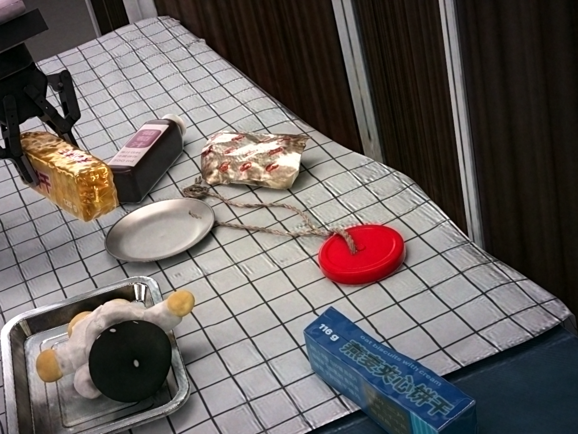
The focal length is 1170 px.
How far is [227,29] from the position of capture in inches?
73.89

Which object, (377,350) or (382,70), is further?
(382,70)

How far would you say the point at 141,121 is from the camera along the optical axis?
1662mm

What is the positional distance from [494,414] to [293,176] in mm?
479

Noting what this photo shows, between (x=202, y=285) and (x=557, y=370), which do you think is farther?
(x=202, y=285)

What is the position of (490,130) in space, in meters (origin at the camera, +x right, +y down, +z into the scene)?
(0.205, -0.088, 1.190)

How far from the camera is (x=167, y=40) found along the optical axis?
189.5cm

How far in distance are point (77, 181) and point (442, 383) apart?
471mm

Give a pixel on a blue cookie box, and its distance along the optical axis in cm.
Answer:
(414, 410), 96.5 cm

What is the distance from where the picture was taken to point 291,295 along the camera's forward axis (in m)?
1.228

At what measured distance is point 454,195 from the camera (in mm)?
1365

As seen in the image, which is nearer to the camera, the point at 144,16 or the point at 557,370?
the point at 557,370

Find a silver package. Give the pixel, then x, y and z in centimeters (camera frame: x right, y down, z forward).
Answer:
(258, 167), at (-3.7, -5.9, 141.4)

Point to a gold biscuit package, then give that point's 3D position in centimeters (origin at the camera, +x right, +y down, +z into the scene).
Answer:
[79,173], at (-22.3, -4.6, 124.3)

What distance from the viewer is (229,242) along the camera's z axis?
52.89 inches

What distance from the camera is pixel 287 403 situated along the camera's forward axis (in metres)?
1.085

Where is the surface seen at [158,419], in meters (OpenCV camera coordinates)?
(-0.124, 0.192, 1.105)

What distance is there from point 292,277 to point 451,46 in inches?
11.63

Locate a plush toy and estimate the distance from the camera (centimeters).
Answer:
[118, 333], 110.0 centimeters

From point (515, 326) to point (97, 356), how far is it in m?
0.393

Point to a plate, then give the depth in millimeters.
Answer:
(158, 237), 1384 millimeters

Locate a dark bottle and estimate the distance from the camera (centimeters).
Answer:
(141, 166), 146.0 centimeters

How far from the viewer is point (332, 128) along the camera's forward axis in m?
1.830
